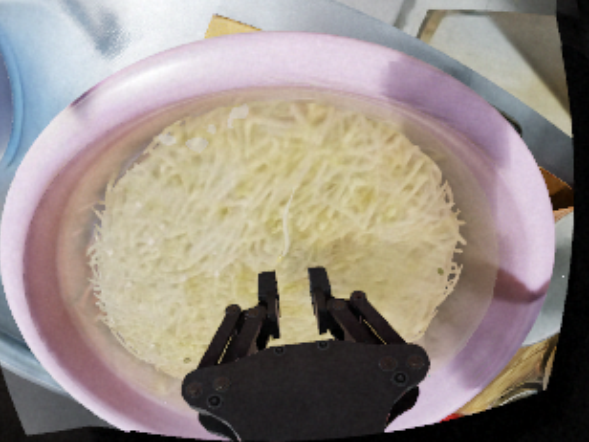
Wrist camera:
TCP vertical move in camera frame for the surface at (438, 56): Up
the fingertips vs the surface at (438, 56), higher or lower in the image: Lower
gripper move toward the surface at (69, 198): 11.7 centimeters left, then 4.4 centimeters up, then 1.2 centimeters forward
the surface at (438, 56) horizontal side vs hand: Right
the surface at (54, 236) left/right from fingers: 13.6 centimeters left
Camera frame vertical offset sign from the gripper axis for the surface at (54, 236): Up
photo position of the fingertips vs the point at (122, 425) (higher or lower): Higher
